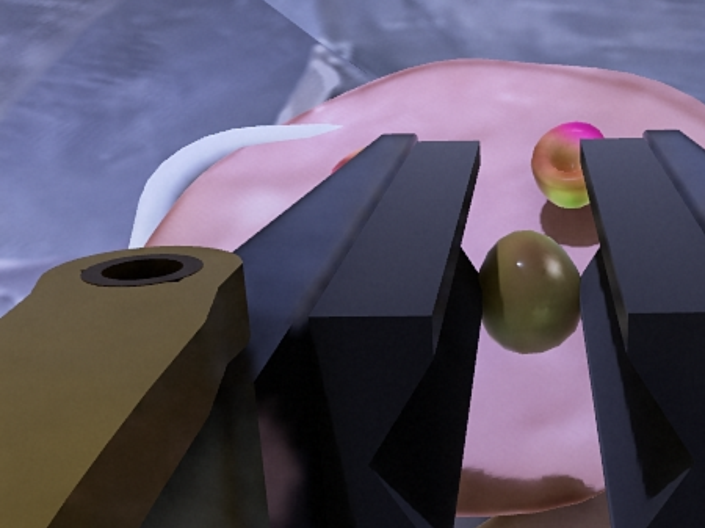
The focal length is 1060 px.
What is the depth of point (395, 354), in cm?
6.5
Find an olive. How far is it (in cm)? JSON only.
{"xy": [520, 287], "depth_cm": 12.5}
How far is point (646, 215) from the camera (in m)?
0.088
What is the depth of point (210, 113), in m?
0.255
